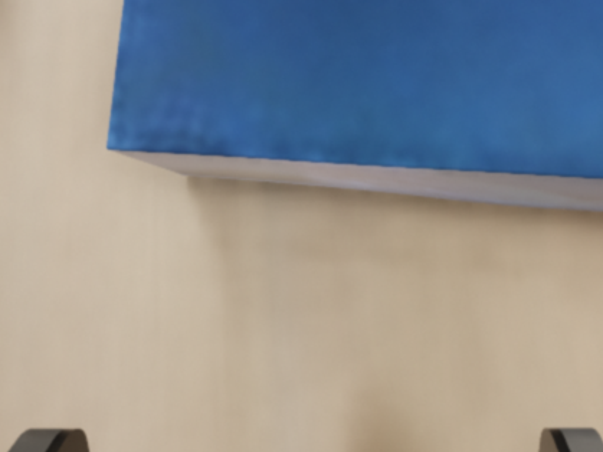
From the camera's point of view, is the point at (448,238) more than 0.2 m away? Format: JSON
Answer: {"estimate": false}
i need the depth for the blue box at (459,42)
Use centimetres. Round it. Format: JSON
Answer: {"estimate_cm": 13}
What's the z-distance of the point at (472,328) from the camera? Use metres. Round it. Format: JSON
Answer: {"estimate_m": 0.16}
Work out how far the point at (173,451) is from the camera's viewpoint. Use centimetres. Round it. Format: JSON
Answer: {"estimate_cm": 18}
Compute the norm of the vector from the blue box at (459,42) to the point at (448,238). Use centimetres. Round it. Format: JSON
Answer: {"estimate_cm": 6}
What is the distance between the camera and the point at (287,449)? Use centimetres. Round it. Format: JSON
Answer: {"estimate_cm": 18}
